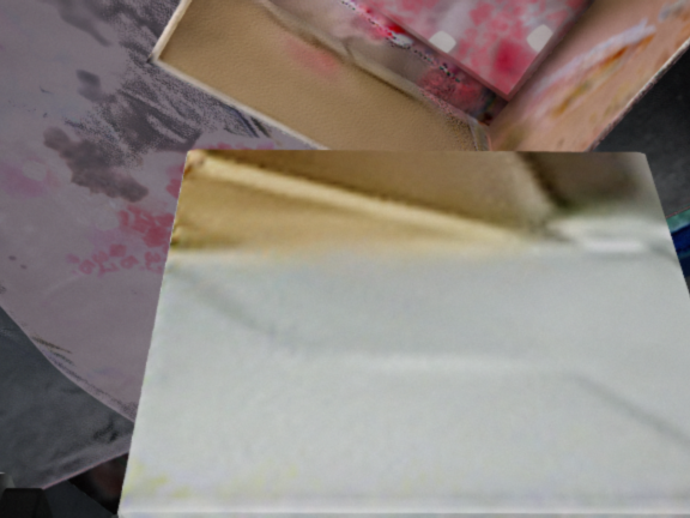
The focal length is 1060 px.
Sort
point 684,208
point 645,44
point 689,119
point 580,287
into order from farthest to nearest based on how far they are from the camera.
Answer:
point 684,208, point 689,119, point 645,44, point 580,287

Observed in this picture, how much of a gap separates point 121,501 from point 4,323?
260mm

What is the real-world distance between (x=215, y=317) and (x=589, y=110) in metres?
0.15

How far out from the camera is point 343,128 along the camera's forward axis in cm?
25.6

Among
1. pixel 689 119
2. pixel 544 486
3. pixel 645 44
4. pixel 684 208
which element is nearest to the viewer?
pixel 544 486

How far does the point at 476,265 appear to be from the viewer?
13.4cm

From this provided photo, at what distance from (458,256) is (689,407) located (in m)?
0.03

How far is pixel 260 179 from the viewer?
0.15m

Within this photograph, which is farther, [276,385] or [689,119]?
[689,119]

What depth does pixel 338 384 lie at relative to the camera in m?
0.12

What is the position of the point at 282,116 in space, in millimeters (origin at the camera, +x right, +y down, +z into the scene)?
(-15, -33, 246)

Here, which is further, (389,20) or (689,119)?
(689,119)

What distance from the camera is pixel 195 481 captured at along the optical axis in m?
0.11

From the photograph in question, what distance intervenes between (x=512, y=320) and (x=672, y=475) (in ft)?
0.09

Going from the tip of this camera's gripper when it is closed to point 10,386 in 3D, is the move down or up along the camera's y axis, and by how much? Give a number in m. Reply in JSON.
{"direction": "down", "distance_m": 0.027}

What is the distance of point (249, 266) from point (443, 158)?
0.03 m

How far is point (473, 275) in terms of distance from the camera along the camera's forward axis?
0.13 m

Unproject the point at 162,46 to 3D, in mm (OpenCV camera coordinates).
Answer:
(-39, -46, 231)

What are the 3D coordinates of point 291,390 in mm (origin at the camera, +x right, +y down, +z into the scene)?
(-6, 15, 119)

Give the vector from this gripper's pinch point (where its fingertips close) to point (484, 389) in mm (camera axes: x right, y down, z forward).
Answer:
(3, -3, 18)

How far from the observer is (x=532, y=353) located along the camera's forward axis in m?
0.12

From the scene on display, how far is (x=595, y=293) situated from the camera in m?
0.13

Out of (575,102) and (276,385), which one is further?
(575,102)

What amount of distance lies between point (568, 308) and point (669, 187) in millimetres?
199

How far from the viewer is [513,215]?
14.1 cm

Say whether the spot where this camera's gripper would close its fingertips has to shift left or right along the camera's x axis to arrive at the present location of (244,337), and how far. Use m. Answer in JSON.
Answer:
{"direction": "left", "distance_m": 0.024}

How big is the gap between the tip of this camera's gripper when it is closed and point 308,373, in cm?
2.6
